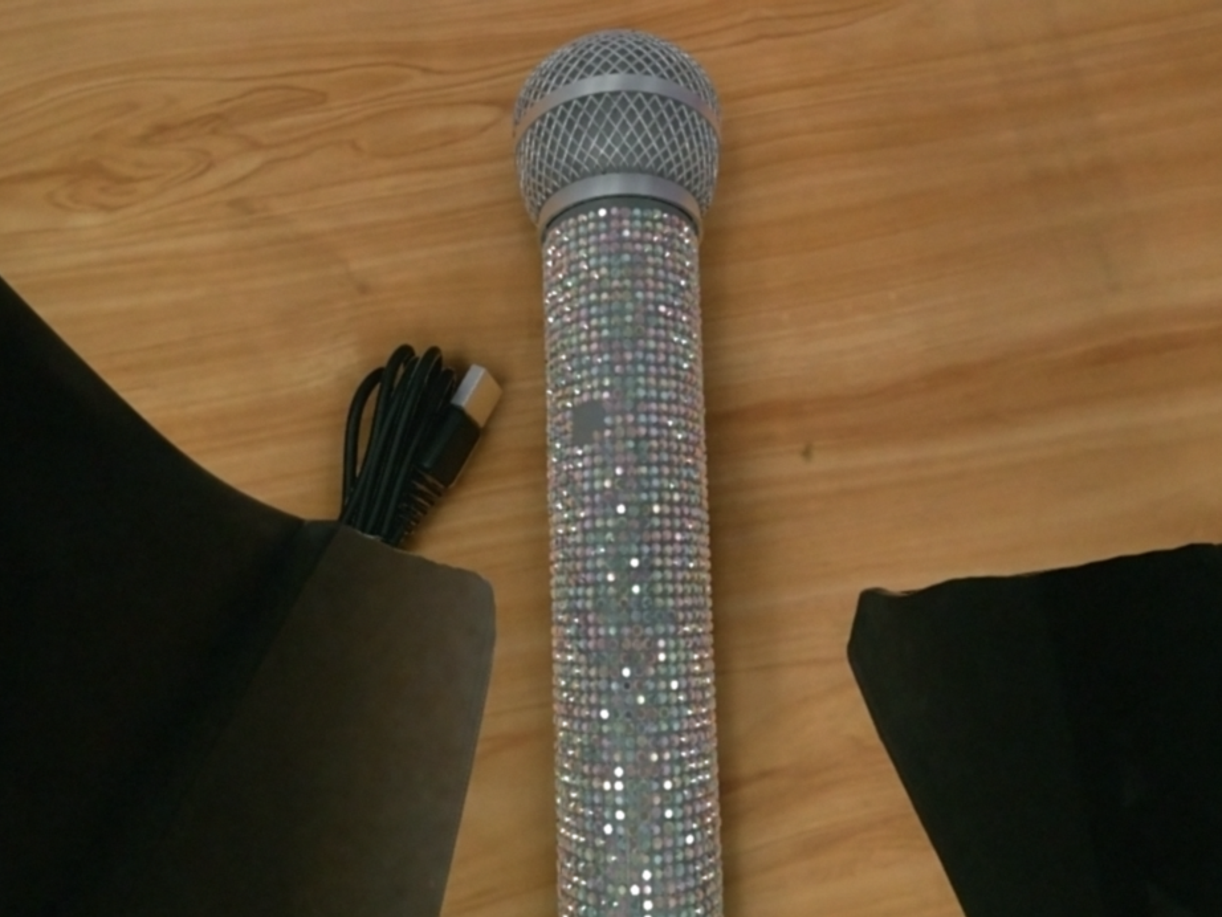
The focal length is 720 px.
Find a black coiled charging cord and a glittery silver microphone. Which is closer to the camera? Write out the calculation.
Black coiled charging cord: pixel (444, 435), depth: about 17.8 cm
Glittery silver microphone: pixel (635, 575), depth: about 14.7 cm
Depths: 14.7 < 17.8
Answer: glittery silver microphone
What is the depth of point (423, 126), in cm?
21.0
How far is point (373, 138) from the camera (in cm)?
20.9
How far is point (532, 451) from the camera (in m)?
0.192
